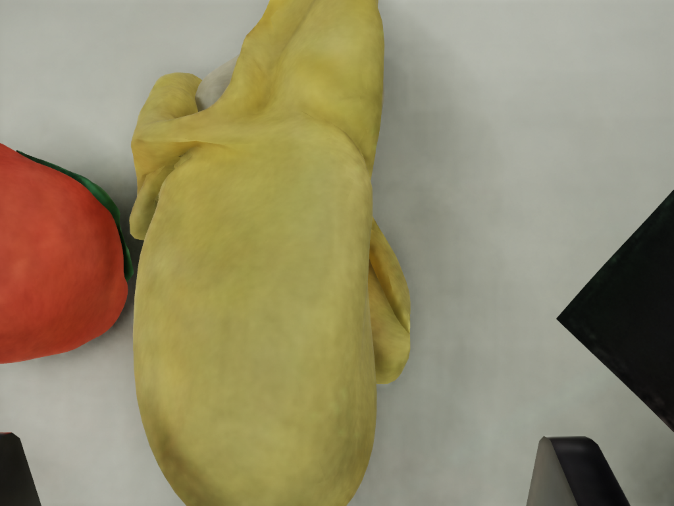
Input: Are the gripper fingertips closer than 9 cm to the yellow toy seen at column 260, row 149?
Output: Yes
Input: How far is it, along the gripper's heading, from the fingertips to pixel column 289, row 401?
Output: The gripper's remaining advance to be level with pixel column 289, row 401 is 0.7 cm.
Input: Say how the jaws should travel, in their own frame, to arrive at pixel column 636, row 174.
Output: The fingertips will meet pixel column 636, row 174 after a gripper-frame move of 9.8 cm right, 0.8 cm up and 10.0 cm forward.
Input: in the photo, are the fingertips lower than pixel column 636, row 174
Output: Yes.
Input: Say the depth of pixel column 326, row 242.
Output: Pixel column 326, row 242 appears at a camera distance of 10.5 cm.
